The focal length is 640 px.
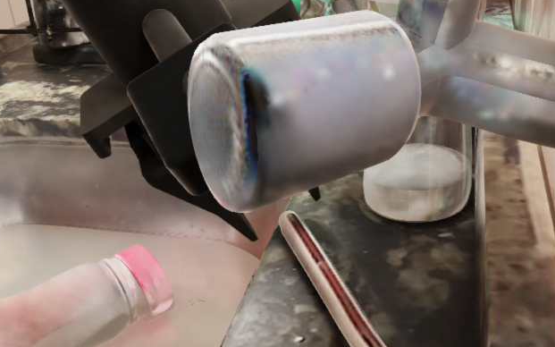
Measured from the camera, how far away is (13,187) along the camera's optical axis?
1.846ft

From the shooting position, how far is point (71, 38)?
0.652 metres

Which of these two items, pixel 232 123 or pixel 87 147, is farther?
pixel 87 147

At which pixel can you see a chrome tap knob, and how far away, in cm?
(357, 86), 13.3 cm

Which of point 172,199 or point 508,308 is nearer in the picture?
point 508,308

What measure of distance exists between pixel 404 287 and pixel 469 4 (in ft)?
0.617

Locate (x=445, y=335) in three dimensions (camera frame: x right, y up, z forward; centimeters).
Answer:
(7.3, -7.1, 27.9)

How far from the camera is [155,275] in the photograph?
1.568 ft

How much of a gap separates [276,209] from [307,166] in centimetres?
35.2

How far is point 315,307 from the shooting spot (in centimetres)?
30.2

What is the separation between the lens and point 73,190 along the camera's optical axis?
553mm

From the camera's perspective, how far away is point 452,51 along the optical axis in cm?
15.3

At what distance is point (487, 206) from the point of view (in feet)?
0.893

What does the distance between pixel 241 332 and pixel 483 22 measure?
0.183m

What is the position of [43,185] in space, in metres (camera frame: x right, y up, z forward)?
(-0.206, -0.011, 0.561)

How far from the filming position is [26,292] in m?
0.451

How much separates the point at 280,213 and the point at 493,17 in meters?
0.249

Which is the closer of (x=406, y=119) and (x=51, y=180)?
(x=406, y=119)
